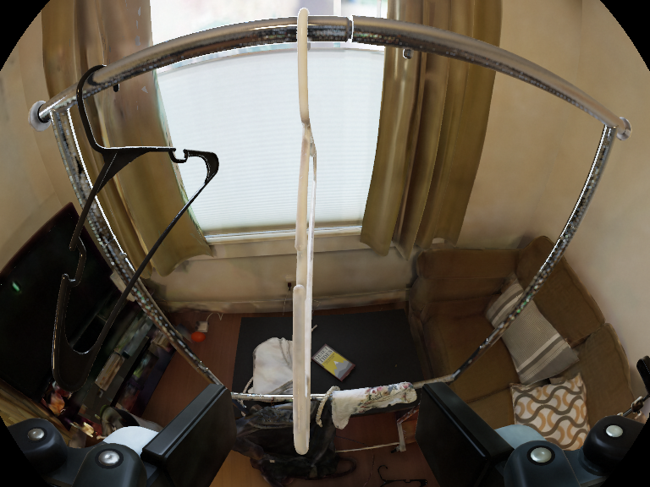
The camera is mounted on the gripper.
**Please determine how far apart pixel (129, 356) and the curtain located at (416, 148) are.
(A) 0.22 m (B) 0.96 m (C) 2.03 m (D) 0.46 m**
C

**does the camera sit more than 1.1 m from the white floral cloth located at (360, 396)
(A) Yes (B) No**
B

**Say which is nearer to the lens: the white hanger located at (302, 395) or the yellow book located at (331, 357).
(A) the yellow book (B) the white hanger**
B

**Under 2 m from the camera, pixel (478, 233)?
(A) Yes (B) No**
A

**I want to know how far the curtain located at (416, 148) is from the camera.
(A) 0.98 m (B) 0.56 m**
A

